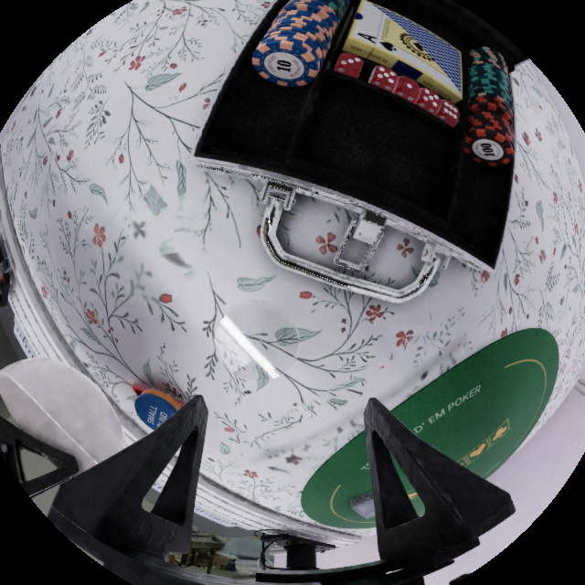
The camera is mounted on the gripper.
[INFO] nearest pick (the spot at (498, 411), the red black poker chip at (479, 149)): the red black poker chip at (479, 149)
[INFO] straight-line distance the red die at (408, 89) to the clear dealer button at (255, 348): 19.9 centimeters
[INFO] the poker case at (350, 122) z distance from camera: 11.1 centimeters
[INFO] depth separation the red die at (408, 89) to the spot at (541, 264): 4.8 centimeters
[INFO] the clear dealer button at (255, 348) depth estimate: 14.4 centimeters
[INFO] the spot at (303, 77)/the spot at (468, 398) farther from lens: the spot at (468, 398)
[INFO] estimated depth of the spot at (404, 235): 13.7 centimeters
